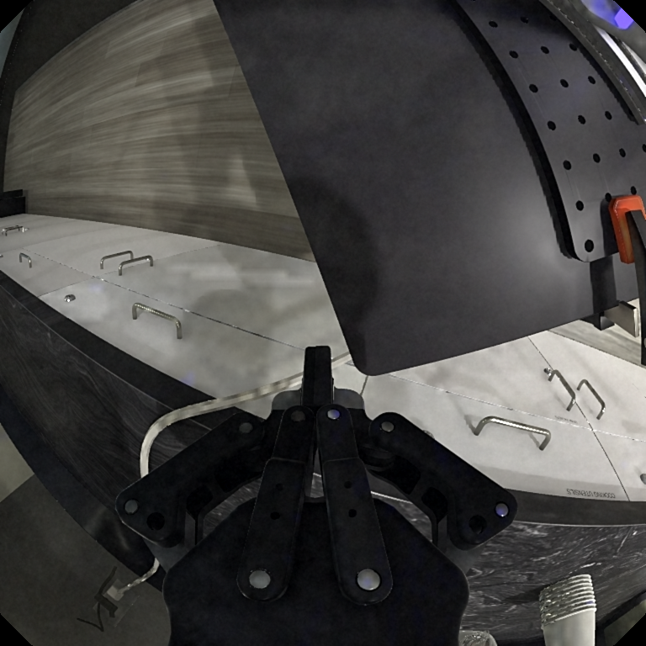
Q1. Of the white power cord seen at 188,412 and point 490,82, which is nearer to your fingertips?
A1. the white power cord seen at 188,412

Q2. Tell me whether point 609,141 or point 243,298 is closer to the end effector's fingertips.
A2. point 609,141

